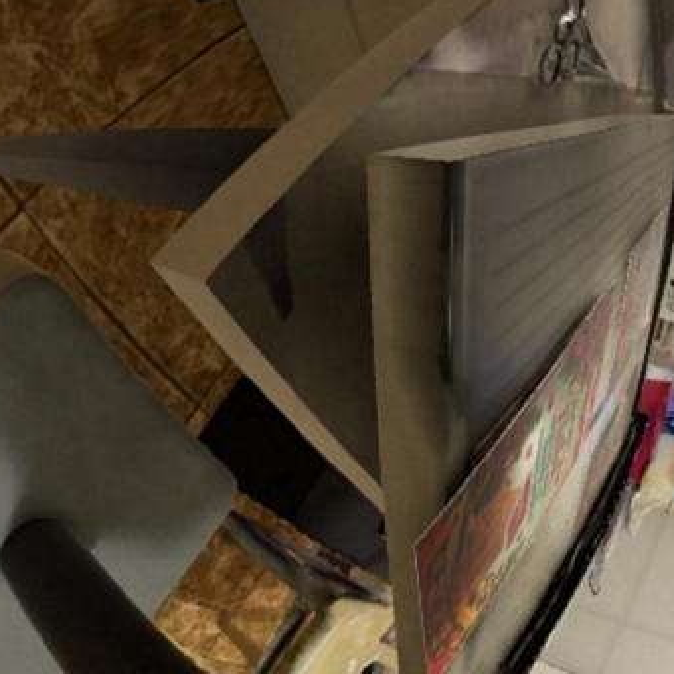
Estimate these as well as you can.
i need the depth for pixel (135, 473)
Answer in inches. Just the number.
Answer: 29.4
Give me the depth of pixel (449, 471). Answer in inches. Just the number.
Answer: 5.2
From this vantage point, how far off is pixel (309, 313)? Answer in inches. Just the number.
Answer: 5.7
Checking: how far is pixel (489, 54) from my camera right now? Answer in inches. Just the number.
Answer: 6.8
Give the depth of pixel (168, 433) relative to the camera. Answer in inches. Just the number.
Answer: 30.7
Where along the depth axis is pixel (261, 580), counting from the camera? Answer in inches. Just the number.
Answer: 57.9
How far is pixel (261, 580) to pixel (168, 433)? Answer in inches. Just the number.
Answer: 35.2
